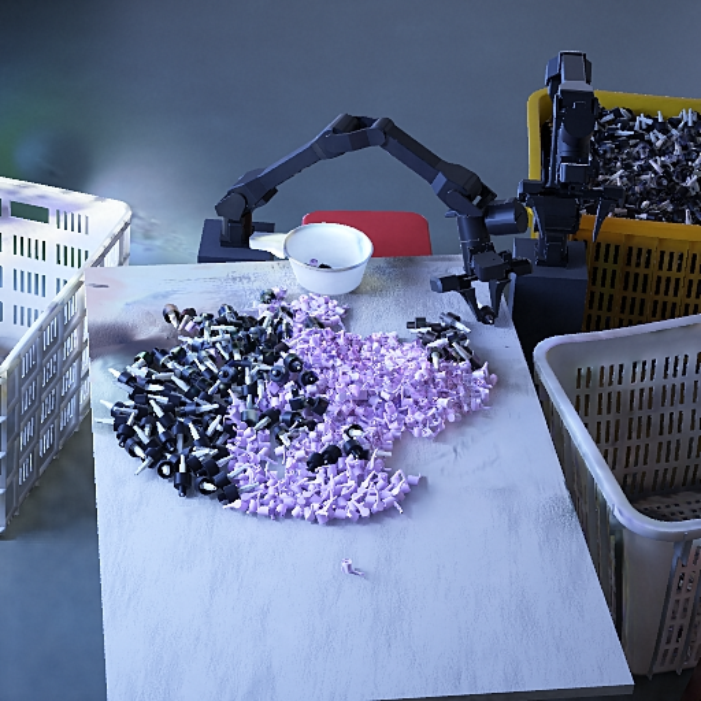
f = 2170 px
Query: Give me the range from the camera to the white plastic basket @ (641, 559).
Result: about 3.71m
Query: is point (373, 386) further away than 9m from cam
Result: no
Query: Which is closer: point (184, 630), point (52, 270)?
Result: point (184, 630)
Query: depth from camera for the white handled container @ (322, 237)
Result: about 4.19m
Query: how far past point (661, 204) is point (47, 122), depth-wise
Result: about 0.98m
